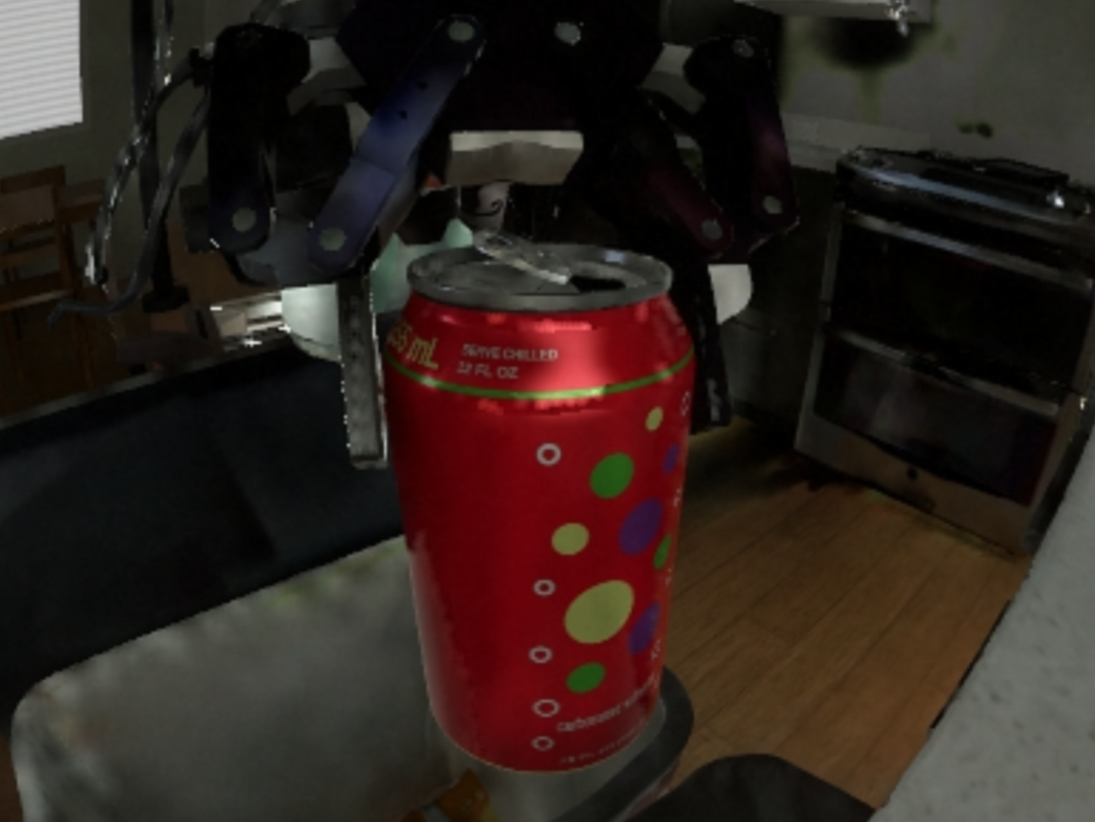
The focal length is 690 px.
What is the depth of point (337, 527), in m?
0.471
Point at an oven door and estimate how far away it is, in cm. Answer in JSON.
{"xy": [985, 473], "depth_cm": 152.3}
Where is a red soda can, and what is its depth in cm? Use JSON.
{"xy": [527, 584], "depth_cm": 12.9}
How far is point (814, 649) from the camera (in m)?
1.324
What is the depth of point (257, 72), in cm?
12.9
